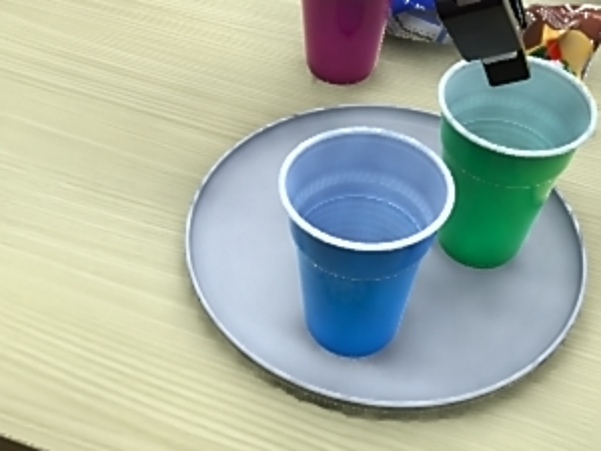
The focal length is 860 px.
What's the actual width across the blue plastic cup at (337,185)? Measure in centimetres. About 8.0 centimeters across.
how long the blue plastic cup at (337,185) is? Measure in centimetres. It's about 12.6 centimeters long.
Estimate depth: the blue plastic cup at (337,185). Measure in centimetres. The depth is 49.9 centimeters.
